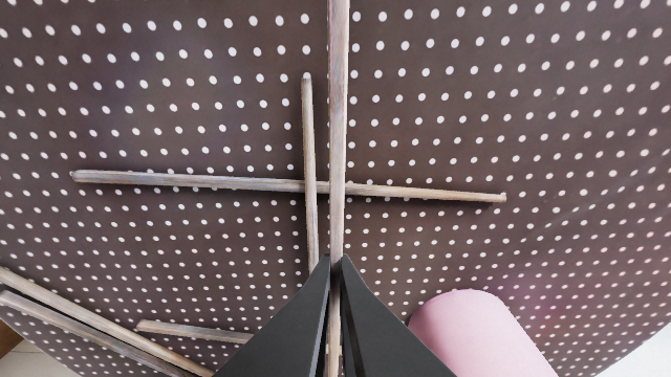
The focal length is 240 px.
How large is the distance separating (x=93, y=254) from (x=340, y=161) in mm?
205

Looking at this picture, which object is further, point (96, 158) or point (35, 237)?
point (35, 237)

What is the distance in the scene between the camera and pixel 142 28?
0.371ft

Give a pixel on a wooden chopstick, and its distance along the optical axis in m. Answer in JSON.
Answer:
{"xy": [337, 131], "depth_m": 0.082}

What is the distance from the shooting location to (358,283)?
8.1 cm

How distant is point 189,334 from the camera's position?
0.654 ft

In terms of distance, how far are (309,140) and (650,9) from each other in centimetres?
16.9

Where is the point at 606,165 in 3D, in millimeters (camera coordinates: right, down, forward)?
(161, -13, 142)

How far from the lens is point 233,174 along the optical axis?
0.476 feet

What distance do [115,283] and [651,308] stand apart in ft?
1.399

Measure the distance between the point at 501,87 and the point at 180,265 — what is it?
233mm

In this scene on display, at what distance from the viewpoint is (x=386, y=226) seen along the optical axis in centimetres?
16.2

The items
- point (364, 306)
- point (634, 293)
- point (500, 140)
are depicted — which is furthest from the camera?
point (634, 293)

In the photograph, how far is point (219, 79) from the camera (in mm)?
122

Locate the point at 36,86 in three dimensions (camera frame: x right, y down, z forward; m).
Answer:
(-0.155, -0.053, 0.124)

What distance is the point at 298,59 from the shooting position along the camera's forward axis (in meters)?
0.119

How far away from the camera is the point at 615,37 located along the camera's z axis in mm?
115

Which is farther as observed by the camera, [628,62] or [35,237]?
[35,237]
